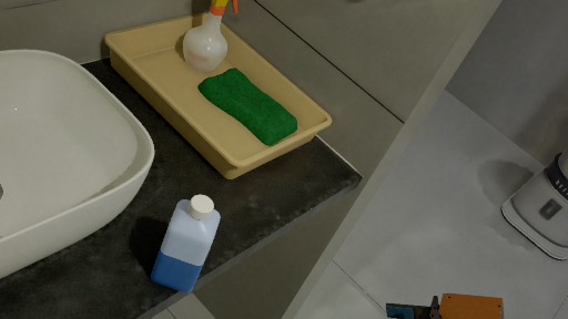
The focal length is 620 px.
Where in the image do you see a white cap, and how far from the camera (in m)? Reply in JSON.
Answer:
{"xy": [205, 206], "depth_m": 0.850}

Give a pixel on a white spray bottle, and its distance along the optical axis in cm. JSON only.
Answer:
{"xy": [203, 40], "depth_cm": 130.5}

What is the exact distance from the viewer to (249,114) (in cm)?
125.8

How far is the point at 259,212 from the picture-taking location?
3.643ft

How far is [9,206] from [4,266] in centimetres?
15.0

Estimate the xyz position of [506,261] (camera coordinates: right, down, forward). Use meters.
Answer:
(0.896, 0.414, 2.485)

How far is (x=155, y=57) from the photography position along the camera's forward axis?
1.330m

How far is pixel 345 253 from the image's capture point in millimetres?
2206

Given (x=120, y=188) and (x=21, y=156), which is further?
(x=21, y=156)

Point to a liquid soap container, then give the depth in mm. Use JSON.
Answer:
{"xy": [171, 269], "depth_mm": 900}

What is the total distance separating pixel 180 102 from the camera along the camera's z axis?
124.9 centimetres

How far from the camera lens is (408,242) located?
2366mm

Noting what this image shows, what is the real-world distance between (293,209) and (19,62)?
1.758 feet

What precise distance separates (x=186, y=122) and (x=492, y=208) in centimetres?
193.4

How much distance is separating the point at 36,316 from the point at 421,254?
1744 mm

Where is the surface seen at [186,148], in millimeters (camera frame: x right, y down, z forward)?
(-183, -20, 1163)

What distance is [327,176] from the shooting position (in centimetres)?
124.9

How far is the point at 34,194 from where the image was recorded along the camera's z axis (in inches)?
37.21

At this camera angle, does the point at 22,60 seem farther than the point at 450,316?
Yes

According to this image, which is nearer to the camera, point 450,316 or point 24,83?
point 450,316
